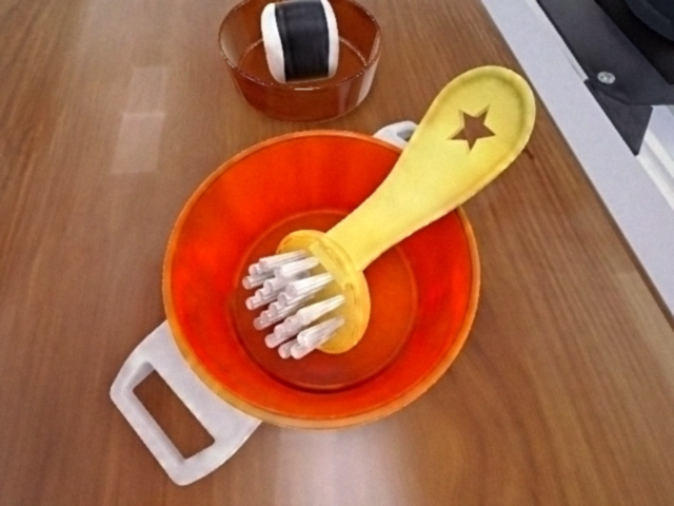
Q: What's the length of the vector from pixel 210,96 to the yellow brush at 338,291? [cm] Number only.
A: 14.1
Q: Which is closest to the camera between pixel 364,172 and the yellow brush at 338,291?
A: yellow brush at 338,291
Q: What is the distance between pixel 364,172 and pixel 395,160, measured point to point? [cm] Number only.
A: 1.4
